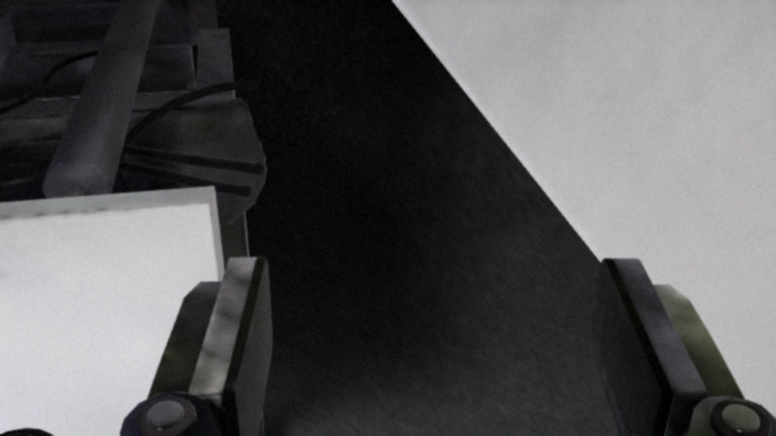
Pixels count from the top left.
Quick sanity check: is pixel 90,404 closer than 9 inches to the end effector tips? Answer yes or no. no
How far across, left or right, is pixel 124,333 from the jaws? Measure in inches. 6.1 inches left
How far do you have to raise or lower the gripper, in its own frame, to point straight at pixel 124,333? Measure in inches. 7.9 inches down
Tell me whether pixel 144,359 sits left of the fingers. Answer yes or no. yes
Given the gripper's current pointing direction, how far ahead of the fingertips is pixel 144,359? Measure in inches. 9.1 inches
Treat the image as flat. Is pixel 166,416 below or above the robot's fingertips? below
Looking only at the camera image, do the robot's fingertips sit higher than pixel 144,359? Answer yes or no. yes
